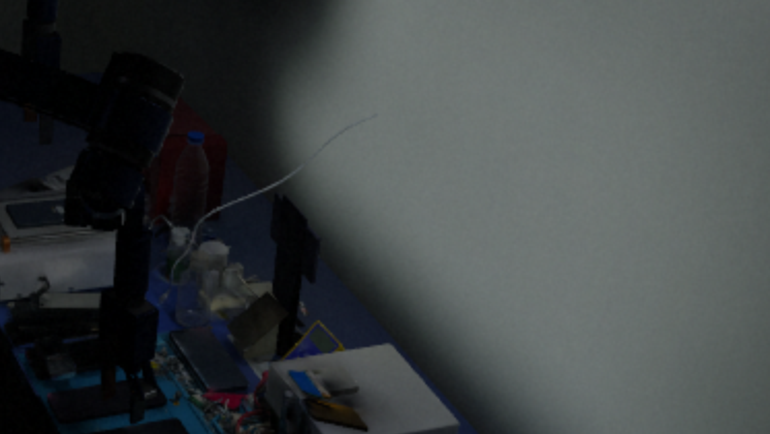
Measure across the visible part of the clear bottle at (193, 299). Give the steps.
Actual size: about 9.4 cm
Opposite edges: (191, 326), (197, 272)
Size in pixels = sqrt((197 - 191)^2 + (326 - 272)^2) = 54 px
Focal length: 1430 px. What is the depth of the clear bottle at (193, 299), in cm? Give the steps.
Depth = focal length * actual size / size in pixels = 1430 * 9.4 / 54 = 248.9 cm
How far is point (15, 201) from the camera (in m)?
2.423
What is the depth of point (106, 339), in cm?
201.6
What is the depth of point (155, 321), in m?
1.974
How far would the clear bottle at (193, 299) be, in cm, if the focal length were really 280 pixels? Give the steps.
Depth = focal length * actual size / size in pixels = 280 * 9.4 / 54 = 48.7 cm
